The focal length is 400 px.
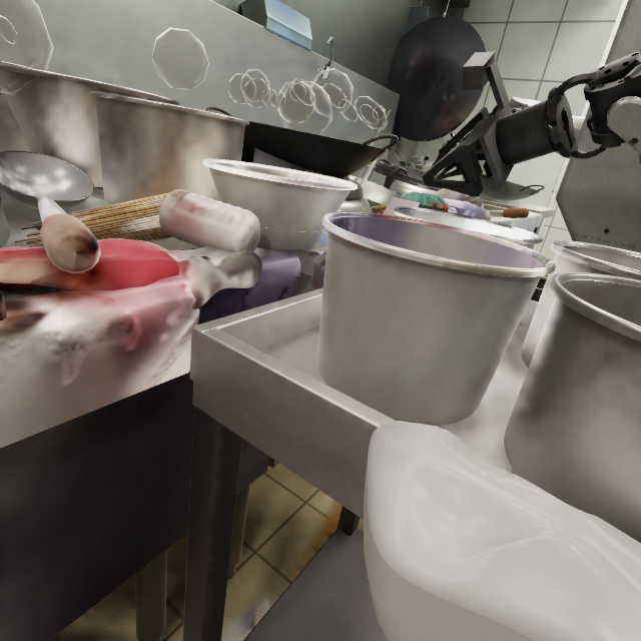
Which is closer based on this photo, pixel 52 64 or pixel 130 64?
pixel 52 64

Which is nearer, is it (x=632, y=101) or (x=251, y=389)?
(x=251, y=389)

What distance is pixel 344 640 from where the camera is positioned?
591mm

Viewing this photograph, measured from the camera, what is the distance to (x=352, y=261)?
252mm

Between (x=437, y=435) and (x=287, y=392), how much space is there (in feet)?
0.310

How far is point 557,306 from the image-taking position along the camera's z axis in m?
0.228

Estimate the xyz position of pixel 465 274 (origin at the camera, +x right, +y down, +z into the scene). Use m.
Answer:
(0.080, -0.025, 0.223)

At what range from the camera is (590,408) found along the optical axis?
0.640 feet

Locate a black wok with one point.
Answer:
(312,149)

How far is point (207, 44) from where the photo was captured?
4.026 ft

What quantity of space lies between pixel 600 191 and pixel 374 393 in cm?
59.4

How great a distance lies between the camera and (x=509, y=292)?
0.236m

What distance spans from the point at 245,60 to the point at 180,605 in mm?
1547

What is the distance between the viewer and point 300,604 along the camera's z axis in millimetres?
628

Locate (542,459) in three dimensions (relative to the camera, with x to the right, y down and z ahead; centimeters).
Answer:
(12.1, 7.6, 22.1)

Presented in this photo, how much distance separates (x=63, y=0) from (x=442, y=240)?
1.097 m

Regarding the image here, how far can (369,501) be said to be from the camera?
181 mm

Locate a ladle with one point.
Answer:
[17,174]

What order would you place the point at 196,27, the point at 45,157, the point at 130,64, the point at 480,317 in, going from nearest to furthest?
1. the point at 480,317
2. the point at 45,157
3. the point at 130,64
4. the point at 196,27
